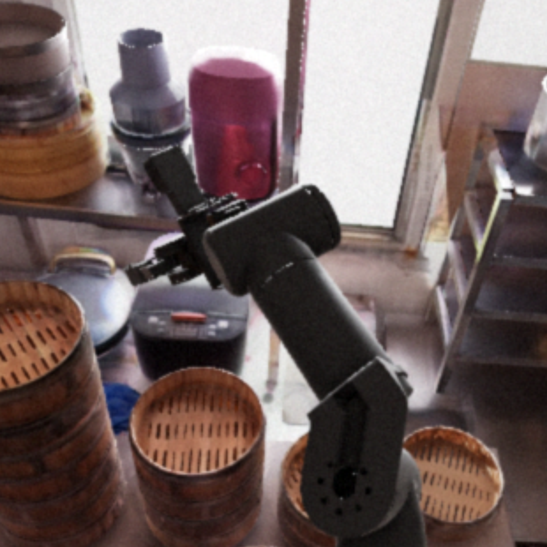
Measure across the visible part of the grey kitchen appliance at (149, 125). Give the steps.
True span: about 31.5 cm
Edge pixels: (146, 204), (153, 30)
Span in pixels = sqrt((153 - 146)^2 + (204 - 30)^2) = 174 px
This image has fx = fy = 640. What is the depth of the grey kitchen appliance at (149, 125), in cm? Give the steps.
Depth = focal length * true span / span in pixels = 640 * 31.5 / 174 = 115.9 cm
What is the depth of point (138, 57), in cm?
110.3
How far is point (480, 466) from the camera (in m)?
1.245
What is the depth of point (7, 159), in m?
1.171
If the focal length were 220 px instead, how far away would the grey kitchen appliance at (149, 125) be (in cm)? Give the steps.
Depth = focal length * true span / span in pixels = 220 * 31.5 / 174 = 39.8 cm
